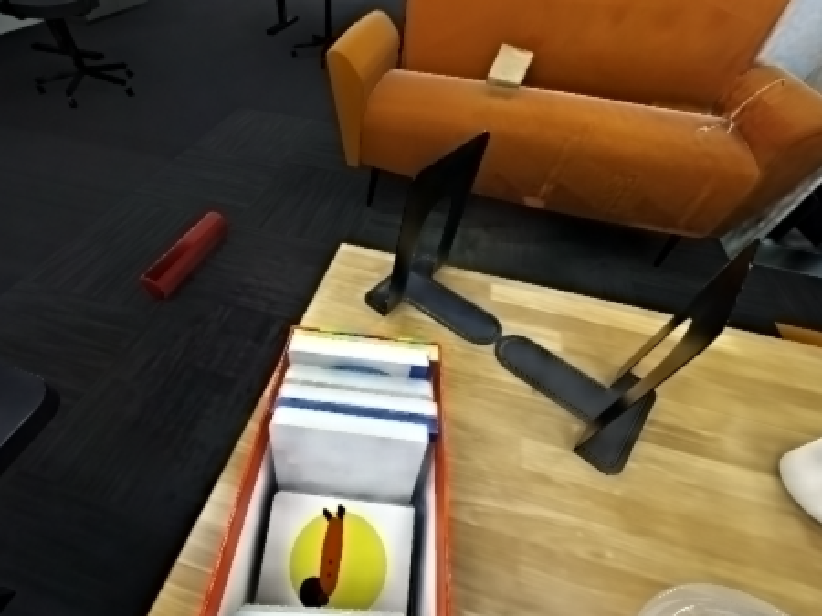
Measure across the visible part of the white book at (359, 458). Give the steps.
Actual size ≈ 8.8 cm
Opposite edges: (272, 447), (420, 466)
Size in the image = √((420 − 272)² + (466 − 447)²) = 149 px
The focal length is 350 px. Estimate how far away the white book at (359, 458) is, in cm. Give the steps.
Depth = focal length × actual size / size in the image = 350 × 8.8 / 149 = 20.7 cm
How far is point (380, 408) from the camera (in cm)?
21.1
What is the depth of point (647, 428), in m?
0.311
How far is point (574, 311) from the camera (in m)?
0.391
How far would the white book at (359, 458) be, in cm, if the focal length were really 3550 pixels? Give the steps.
Depth = focal length × actual size / size in the image = 3550 × 8.8 / 149 = 209.7 cm
